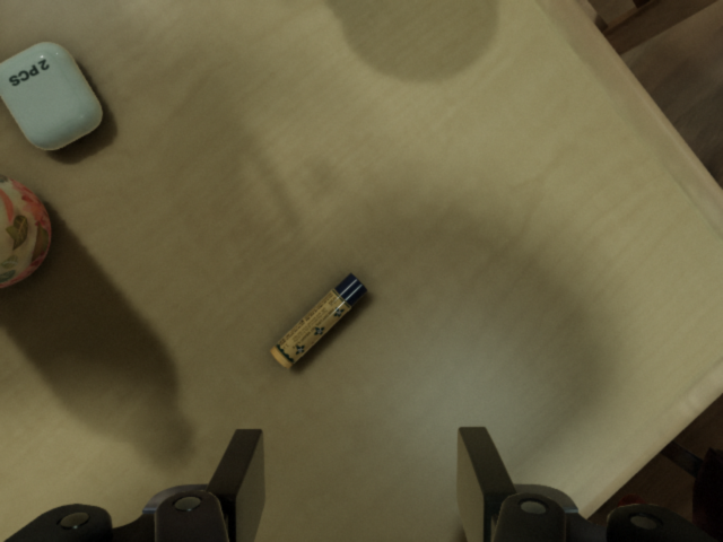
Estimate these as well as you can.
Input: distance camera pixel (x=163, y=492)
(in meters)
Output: Roughly 0.126 meters.
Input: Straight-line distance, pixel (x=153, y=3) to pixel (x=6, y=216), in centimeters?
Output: Roughly 14.9 centimeters.
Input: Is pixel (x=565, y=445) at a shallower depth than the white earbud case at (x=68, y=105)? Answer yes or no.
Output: No.
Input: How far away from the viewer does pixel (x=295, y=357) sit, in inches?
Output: Roughly 14.0 inches.
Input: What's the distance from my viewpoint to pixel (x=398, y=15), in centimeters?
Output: Roughly 36.0 centimeters.
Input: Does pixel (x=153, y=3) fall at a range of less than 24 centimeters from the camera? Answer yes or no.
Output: No.
